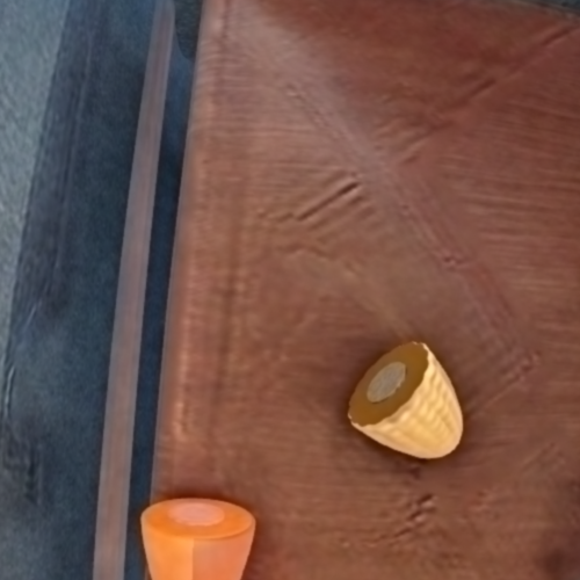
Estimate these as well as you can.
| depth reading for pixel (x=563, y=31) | 256 mm. |
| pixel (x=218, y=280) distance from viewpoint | 217 mm. |
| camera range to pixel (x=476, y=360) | 218 mm. |
